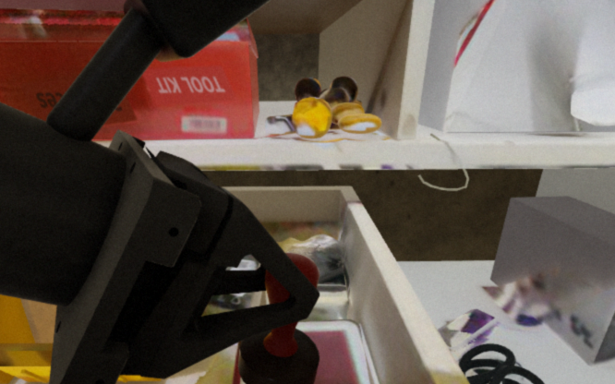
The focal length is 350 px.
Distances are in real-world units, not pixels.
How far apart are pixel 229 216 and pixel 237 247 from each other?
0.49 inches

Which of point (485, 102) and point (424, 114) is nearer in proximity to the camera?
point (485, 102)

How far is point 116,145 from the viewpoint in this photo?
143 millimetres

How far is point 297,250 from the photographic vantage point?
304 mm

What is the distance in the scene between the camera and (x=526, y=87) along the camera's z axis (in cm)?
28.1

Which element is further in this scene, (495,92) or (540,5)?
(495,92)

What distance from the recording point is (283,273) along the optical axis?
0.471 feet

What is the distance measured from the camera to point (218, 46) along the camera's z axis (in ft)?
0.805

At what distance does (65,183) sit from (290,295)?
0.103 meters

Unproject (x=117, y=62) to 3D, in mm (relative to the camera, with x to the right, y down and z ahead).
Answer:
(-59, -39, 105)

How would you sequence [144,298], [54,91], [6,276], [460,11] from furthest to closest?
[460,11]
[54,91]
[144,298]
[6,276]

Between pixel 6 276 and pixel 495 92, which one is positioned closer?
pixel 6 276

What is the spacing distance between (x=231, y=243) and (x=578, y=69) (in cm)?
28.6

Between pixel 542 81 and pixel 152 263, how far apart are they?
288 mm

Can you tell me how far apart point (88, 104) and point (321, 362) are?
7.79 inches

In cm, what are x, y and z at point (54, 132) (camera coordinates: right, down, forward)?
(-7.7, -1.8, 10.0)

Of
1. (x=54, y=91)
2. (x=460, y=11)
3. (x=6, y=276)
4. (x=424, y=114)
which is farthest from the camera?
(x=424, y=114)

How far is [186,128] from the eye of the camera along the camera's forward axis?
0.259m

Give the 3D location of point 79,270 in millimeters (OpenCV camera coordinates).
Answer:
(-66, 23, 94)

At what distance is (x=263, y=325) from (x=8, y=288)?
92 mm

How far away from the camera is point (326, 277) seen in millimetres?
311

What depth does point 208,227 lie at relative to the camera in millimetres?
105

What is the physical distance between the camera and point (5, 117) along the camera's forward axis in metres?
0.090
